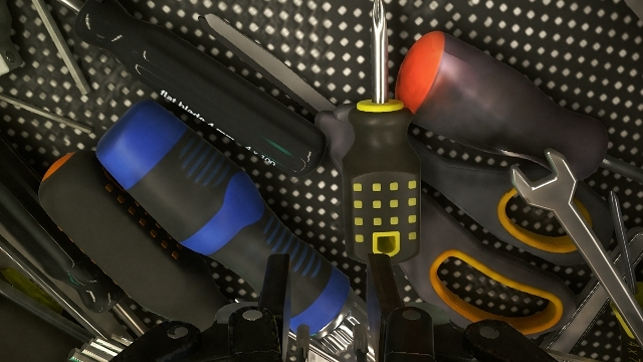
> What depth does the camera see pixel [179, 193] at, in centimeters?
24.3 cm
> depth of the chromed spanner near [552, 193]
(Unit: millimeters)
252 mm
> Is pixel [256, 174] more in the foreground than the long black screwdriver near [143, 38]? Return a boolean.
false
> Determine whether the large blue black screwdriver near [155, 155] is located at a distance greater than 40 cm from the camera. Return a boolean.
false
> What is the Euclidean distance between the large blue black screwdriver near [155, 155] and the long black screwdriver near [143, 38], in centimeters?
4.2 cm
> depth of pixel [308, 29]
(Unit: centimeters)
25.6 cm
